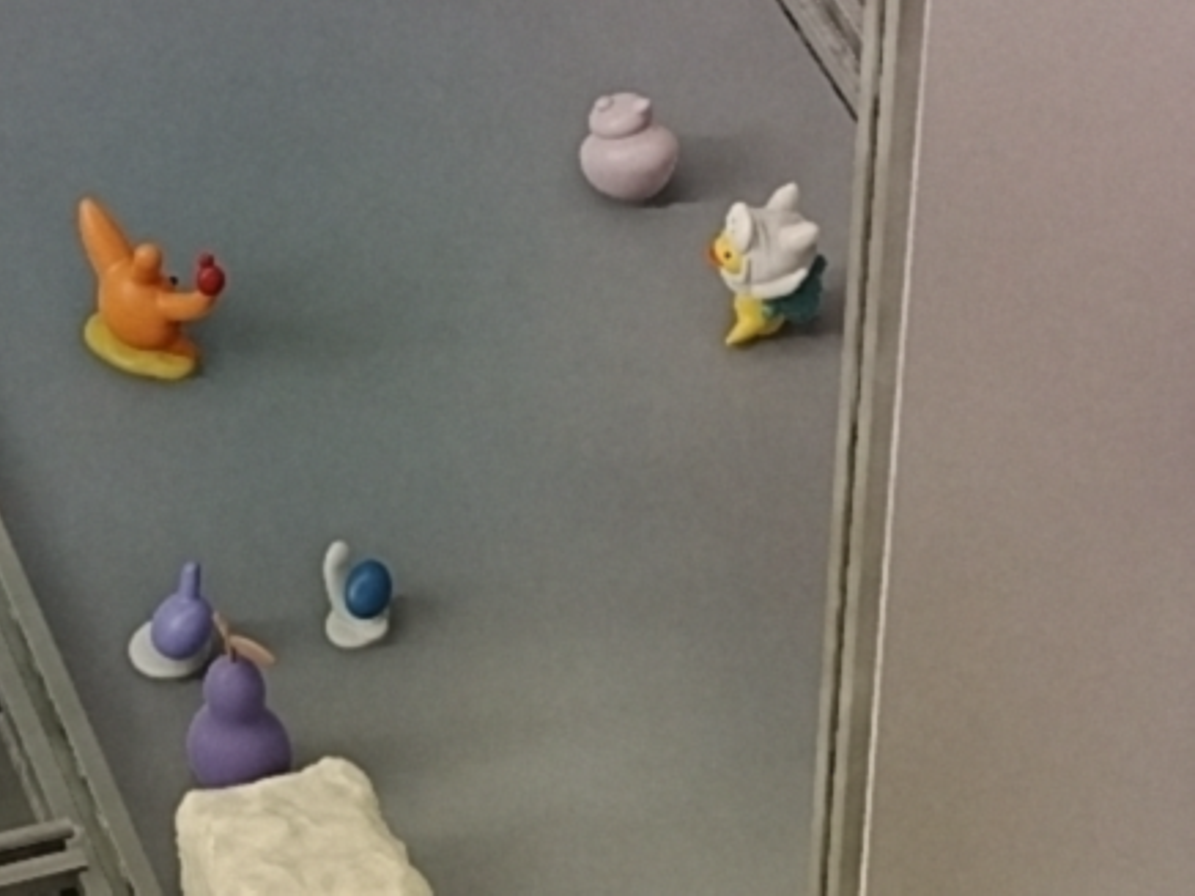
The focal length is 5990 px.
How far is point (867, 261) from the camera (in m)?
2.14
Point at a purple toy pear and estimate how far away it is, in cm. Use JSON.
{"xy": [239, 738], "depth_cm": 243.3}
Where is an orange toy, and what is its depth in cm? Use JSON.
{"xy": [121, 330], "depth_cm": 266.9}
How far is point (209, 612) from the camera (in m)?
2.51
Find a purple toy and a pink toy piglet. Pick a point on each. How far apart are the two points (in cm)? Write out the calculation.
Purple toy: at (179, 648), depth ≈ 250.8 cm
Pink toy piglet: at (645, 149), depth ≈ 274.2 cm
Gap in the image plane ≈ 30.0 cm
Depth gap = 274.2 − 250.8 = 23.4 cm
Distance = √(gap in the image plane² + depth gap²) = √(30.0² + 23.4²) = 38.0 cm
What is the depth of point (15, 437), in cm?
264.3
